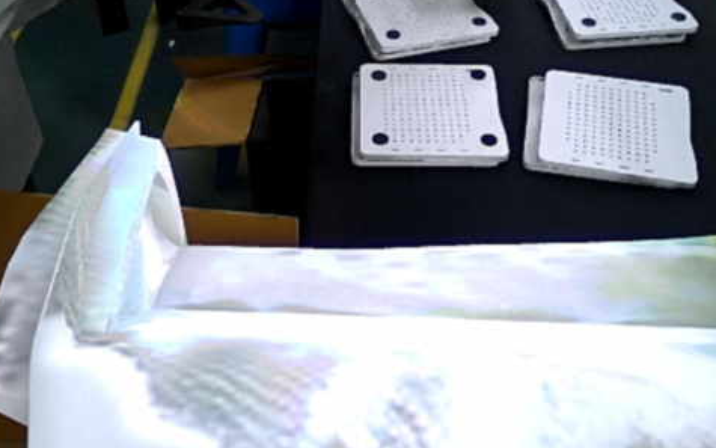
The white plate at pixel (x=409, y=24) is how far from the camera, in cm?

Approximately 63.9 centimetres.

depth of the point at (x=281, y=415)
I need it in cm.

Approximately 24.7 centimetres.

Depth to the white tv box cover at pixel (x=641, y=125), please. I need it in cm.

Approximately 55.0 centimetres.

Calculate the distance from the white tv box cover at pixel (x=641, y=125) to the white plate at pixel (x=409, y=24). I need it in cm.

Approximately 20.2 centimetres.

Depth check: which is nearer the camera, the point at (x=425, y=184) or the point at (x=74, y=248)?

The point at (x=74, y=248).

